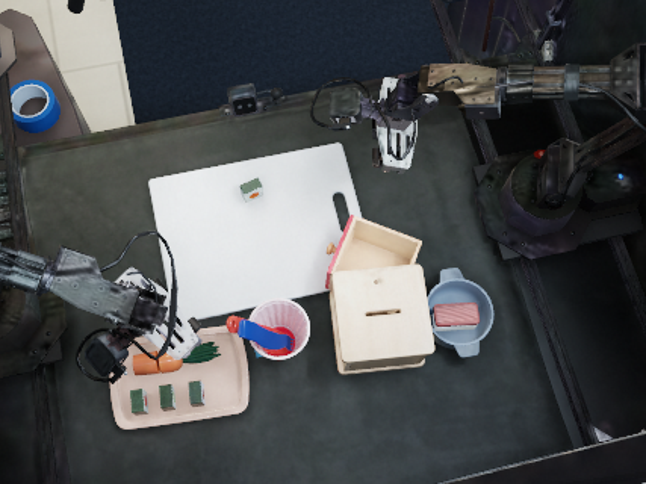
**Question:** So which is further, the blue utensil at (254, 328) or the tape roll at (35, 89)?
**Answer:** the tape roll

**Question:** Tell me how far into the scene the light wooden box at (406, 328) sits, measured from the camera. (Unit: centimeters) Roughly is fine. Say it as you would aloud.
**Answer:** one hundred twenty-two centimetres

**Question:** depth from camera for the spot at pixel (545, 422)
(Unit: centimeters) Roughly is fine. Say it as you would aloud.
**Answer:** one hundred thirty centimetres

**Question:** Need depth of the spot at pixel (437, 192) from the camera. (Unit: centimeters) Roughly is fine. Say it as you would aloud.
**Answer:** one hundred forty-three centimetres

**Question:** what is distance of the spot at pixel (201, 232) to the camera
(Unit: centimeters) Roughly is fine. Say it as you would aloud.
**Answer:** one hundred thirty-eight centimetres

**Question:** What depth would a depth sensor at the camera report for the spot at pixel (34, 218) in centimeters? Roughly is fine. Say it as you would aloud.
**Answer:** one hundred thirty-nine centimetres

